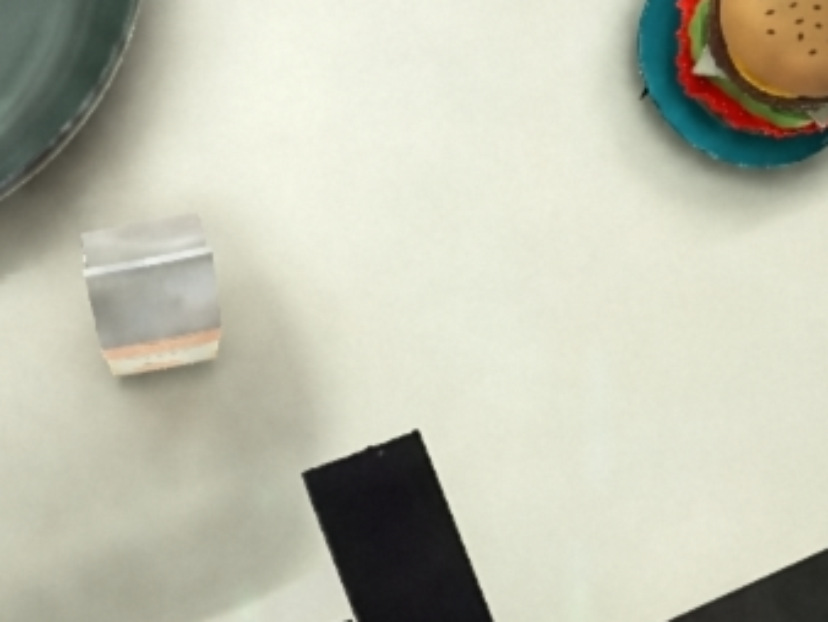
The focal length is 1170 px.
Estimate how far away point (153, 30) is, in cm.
47.4
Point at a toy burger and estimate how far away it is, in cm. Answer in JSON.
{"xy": [763, 74], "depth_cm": 43.9}
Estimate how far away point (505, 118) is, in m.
0.48
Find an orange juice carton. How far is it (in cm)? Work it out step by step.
Location: (148, 292)
Endpoints: (91, 306), (215, 283)
Apparent size = √((215 - 91)² + (306 - 283)²) = 126 px
True size ≈ 3.9 cm
Distance from the camera = focal length · true size / apparent size = 1170 · 3.9 / 126 = 36.2 cm
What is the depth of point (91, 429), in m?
0.45
